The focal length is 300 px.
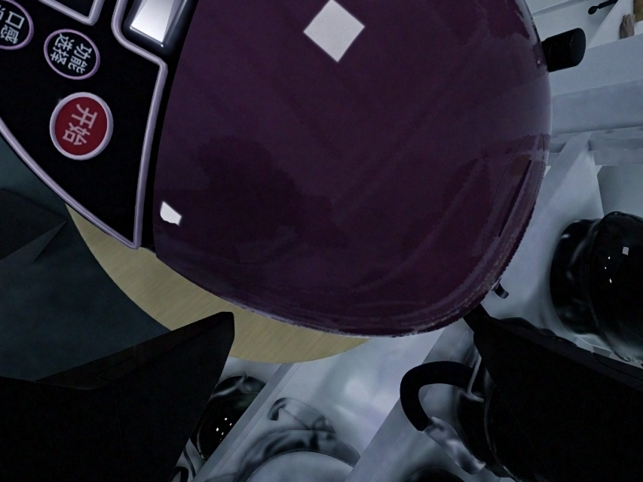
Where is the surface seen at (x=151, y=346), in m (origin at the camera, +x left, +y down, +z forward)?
(0.041, 0.025, 0.074)

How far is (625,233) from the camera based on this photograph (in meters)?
0.65

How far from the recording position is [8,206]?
68.5cm

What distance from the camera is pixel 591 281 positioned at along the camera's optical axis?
670 millimetres

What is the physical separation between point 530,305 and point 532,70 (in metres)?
0.75

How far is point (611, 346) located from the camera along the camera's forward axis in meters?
0.74

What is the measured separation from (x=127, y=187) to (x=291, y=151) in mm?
65

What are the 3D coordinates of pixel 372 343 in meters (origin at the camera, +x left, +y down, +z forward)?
(-0.181, 0.358, 1.031)

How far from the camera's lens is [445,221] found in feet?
0.55

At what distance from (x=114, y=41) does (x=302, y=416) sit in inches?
40.62

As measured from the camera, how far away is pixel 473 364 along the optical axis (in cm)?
59.9

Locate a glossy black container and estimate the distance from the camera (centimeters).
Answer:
(627, 279), 63.3 centimeters

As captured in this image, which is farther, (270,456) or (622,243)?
(270,456)

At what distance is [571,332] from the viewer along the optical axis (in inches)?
33.15

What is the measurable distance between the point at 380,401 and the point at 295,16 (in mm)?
1236

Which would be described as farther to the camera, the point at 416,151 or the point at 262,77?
the point at 416,151

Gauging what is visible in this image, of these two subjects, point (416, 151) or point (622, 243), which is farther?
point (622, 243)

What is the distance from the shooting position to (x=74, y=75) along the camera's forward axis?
0.354 feet
